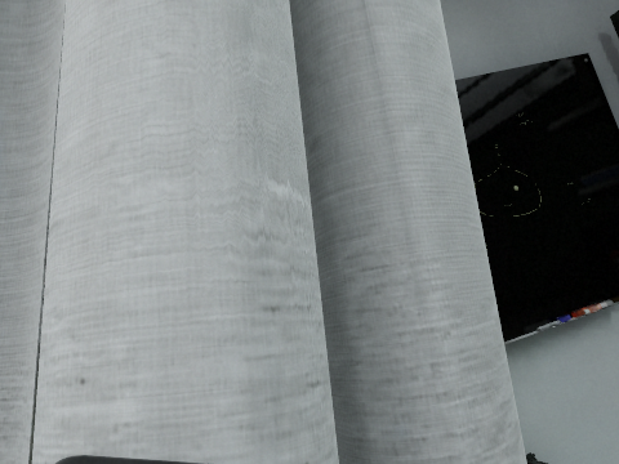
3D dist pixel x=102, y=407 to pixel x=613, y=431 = 197.3 cm
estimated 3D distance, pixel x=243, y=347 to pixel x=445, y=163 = 12.8 cm
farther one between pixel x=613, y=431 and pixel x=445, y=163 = pixel x=613, y=431
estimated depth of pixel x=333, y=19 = 20.6 cm
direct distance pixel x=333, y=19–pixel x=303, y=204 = 10.7 cm
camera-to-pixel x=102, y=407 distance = 10.5 cm
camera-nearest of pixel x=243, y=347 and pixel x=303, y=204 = pixel x=243, y=347
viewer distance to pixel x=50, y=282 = 12.3 cm
